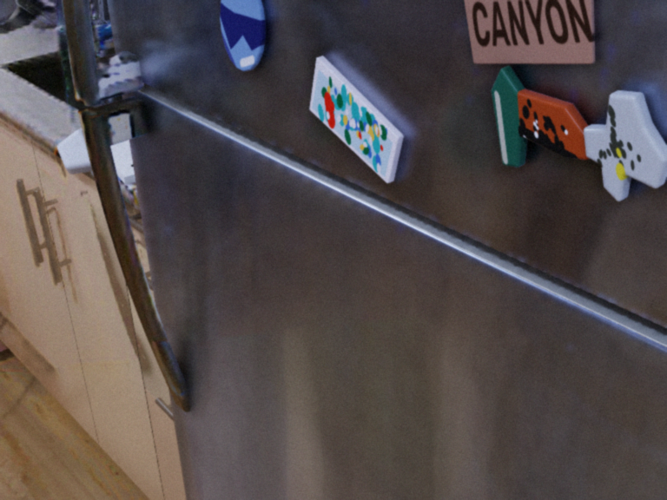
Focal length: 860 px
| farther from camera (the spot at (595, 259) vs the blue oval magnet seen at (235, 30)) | The blue oval magnet seen at (235, 30) |
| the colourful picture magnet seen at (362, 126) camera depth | 24.1in |
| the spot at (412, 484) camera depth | 29.5in |
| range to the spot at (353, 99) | 24.0in |
